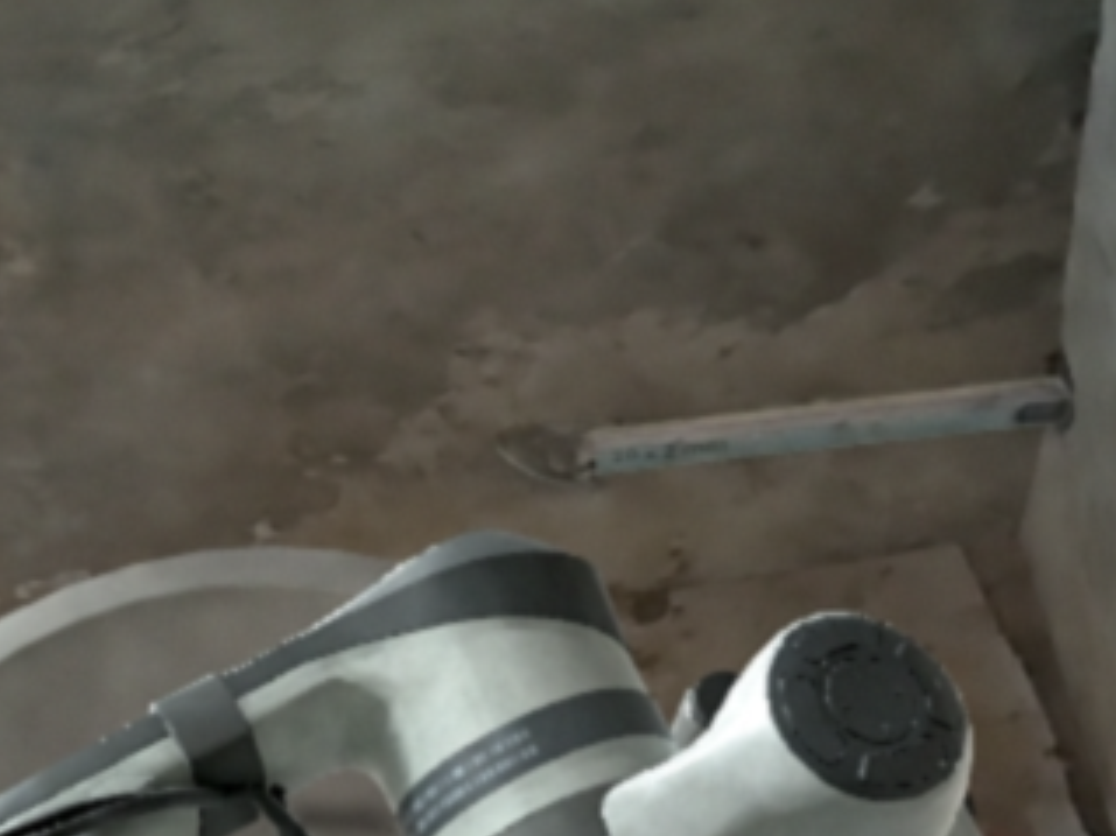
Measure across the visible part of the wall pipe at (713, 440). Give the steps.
Real size: about 30.7 cm
Opposite edges: (503, 456), (1066, 415)
Size in pixels = sqrt((1066 - 503)^2 + (456 - 415)^2) = 564 px
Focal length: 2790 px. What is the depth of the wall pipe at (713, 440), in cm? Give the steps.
Distance = focal length * real size / size in pixels = 2790 * 30.7 / 564 = 151.9 cm
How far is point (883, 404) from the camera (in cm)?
151.9
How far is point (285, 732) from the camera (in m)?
0.911
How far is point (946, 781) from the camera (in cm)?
88.3
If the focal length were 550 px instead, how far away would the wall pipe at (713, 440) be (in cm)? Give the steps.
Distance = focal length * real size / size in pixels = 550 * 30.7 / 564 = 29.9 cm
